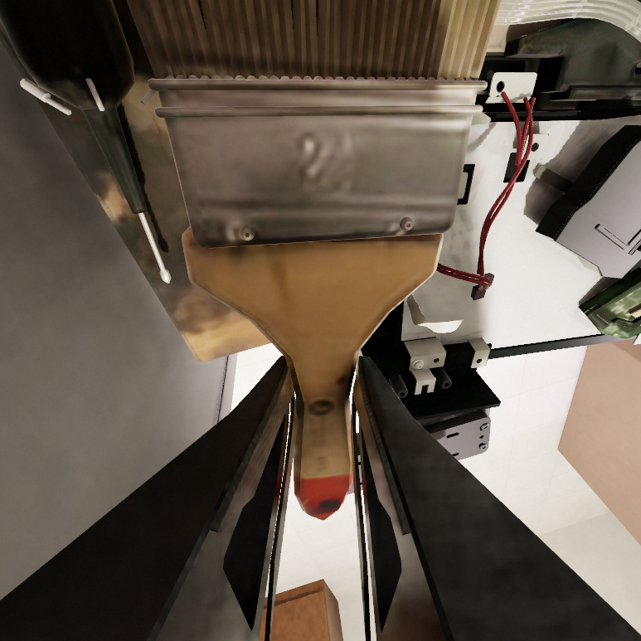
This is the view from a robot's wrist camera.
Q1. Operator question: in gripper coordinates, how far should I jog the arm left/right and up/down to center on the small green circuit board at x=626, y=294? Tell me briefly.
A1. The gripper should go 6.8 inches right and 0.7 inches down.

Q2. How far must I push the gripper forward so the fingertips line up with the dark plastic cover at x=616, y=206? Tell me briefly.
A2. Roughly 2.6 inches ahead of the tips.

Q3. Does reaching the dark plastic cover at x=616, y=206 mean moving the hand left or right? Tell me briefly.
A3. For the dark plastic cover at x=616, y=206, it's right.

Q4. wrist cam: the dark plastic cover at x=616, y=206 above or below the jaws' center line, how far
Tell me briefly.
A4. 1.4 inches up.

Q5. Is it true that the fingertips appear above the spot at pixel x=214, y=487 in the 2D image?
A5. Yes.

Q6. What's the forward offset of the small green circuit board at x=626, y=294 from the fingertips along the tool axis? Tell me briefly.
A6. 3.0 inches forward.

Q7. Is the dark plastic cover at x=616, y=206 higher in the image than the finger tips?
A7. Yes.

